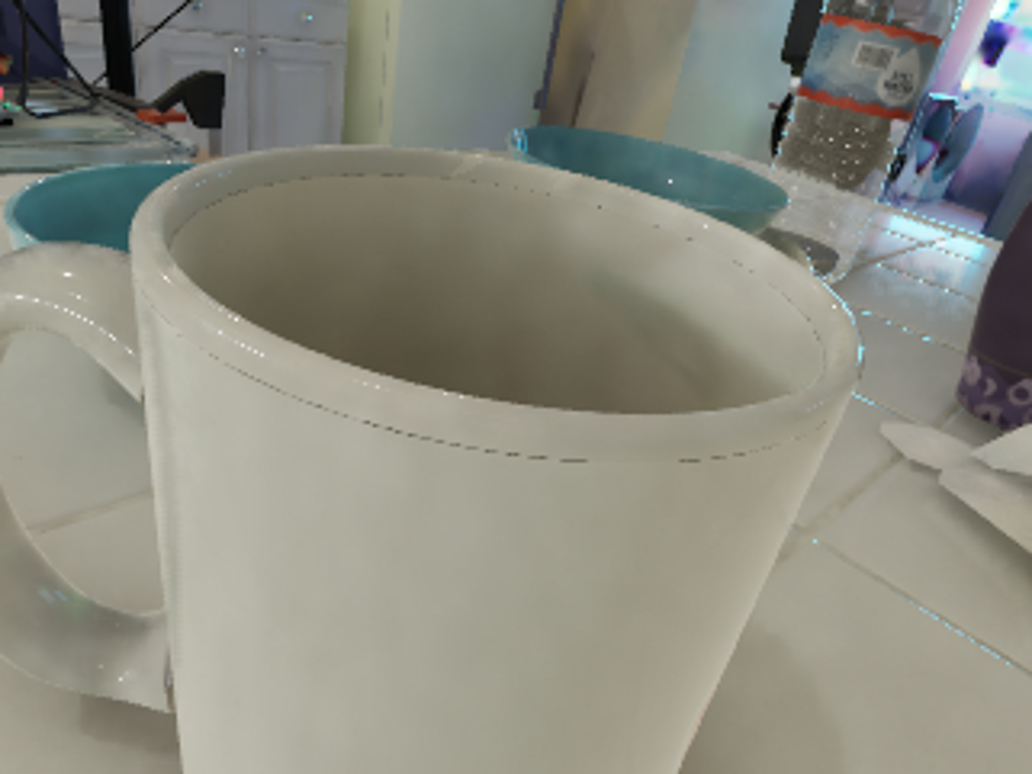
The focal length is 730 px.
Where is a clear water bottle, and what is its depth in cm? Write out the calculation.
Position in the image: (885, 40)
Edges: (807, 67), (912, 113)
Size in the image = √((912 - 807)² + (113 - 67)²) = 115 px
True size ≈ 5.9 cm
Distance = focal length · true size / size in the image = 730 · 5.9 / 115 = 37.5 cm
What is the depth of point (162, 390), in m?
0.067
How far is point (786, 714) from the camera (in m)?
0.159
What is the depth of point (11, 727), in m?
0.127
